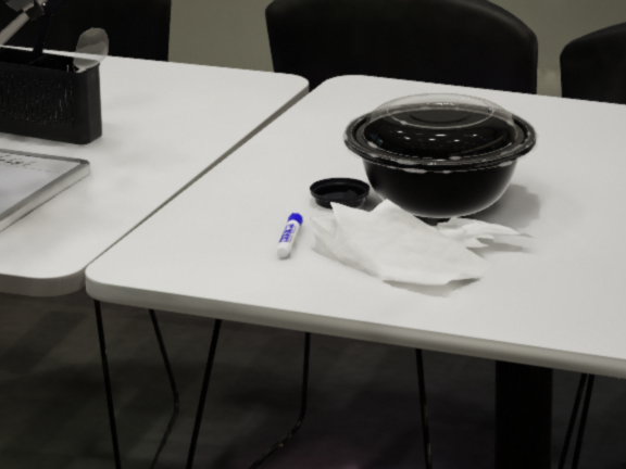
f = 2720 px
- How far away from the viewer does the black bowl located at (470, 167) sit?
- 3.54 meters
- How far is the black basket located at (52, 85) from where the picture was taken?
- 3.91 meters
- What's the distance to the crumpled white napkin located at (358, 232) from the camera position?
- 3.49 meters
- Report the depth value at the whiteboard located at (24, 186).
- 3.73 meters
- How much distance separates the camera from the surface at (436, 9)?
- 4.40 meters
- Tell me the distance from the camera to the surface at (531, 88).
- 4.29 meters
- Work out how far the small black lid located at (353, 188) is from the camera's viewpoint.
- 3.72 meters
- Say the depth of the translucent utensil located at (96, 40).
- 3.84 meters
